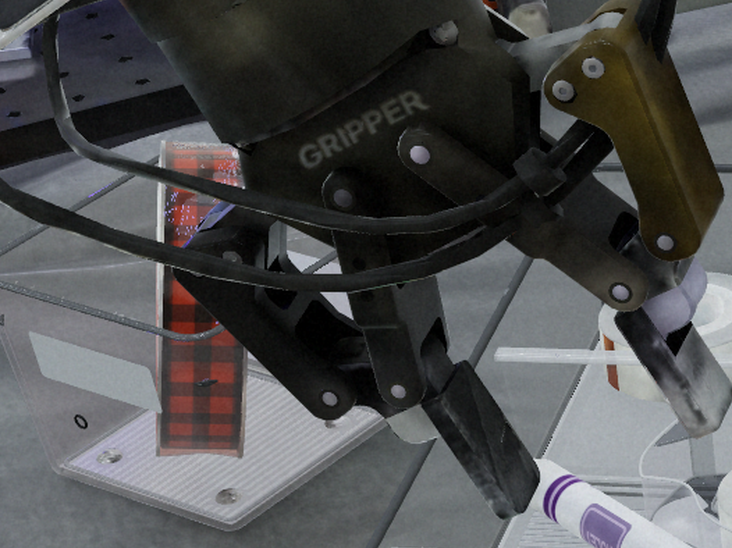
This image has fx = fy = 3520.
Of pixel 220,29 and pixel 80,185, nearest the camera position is pixel 220,29.
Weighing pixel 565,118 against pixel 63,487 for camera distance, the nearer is pixel 63,487.
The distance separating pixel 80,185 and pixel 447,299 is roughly 16 cm.
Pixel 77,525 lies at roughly 108 cm from the camera.
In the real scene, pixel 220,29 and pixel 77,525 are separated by 30 cm, point to point.
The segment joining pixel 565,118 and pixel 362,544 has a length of 28 cm.
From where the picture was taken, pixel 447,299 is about 118 cm away.
